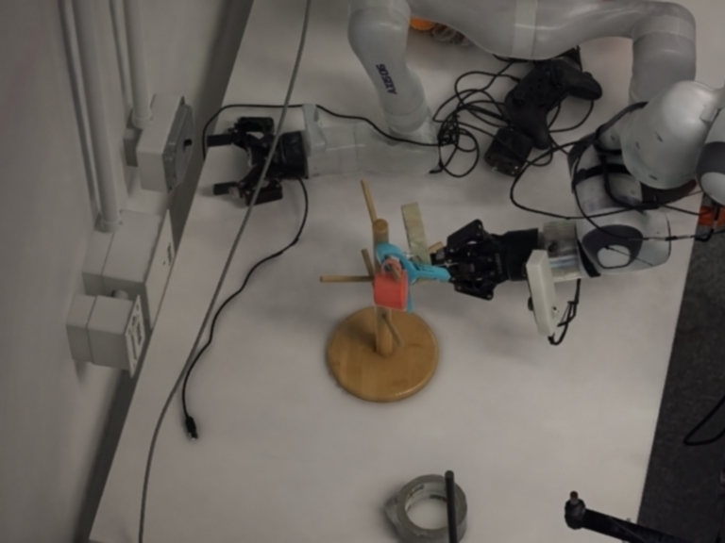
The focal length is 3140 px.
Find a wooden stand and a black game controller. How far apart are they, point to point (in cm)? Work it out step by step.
Wooden stand: pixel (359, 349), depth ≈ 463.0 cm
Black game controller: pixel (533, 91), depth ≈ 484.2 cm
Offset across the image ≈ 47.1 cm
Depth offset = 484.2 - 463.0 = 21.2 cm
Straight-line distance = √(offset across the image² + depth offset²) = √(47.1² + 21.2²) = 51.7 cm
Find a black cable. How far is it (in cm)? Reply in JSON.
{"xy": [192, 423], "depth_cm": 456.4}
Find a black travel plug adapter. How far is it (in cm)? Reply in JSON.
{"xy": [494, 156], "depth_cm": 478.4}
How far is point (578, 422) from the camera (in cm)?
458.4
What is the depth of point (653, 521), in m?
5.33
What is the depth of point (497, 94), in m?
4.90
